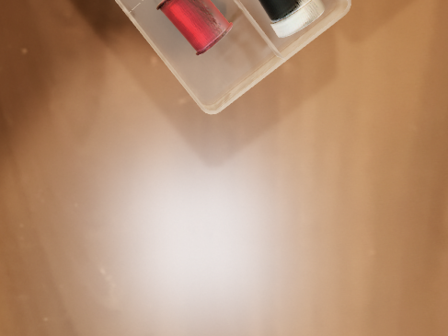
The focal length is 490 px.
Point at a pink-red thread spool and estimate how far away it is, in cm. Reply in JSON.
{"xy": [183, 9], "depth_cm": 17.5}
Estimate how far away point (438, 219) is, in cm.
23.0
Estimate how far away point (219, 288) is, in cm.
22.9
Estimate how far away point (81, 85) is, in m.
0.197
